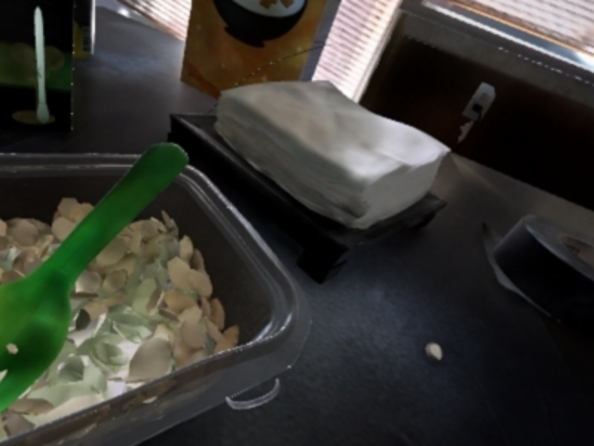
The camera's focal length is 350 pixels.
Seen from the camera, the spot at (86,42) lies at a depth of 0.46 m.
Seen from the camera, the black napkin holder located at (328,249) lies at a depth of 0.25 m.
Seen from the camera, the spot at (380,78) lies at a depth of 1.26 m.
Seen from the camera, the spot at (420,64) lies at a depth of 1.22 m.
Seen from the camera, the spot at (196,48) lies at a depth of 0.52 m.
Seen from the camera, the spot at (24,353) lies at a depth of 0.10 m.
